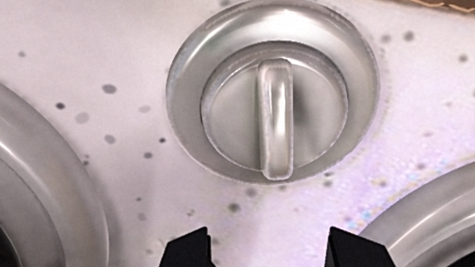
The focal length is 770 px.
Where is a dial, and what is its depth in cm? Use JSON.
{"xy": [266, 105], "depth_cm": 16.8}
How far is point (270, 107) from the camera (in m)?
0.168
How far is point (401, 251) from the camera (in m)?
0.206
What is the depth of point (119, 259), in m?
0.221
